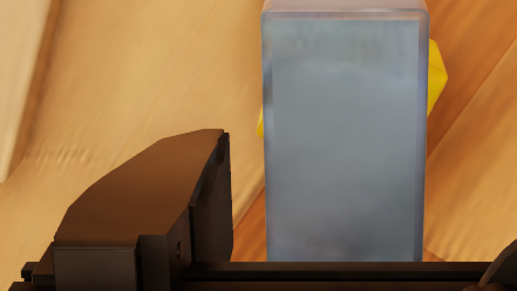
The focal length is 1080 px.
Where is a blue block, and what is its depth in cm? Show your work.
Position in the image: (376, 85)
Endpoints: (262, 119), (426, 119)
Size in the image = 426 − 262 = 164 px
Actual size ≈ 2.9 cm
Depth = focal length × actual size ÷ size in the image = 1080 × 2.9 ÷ 164 = 19.1 cm
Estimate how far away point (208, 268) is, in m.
0.150
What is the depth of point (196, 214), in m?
0.151
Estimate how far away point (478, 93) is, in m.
0.253
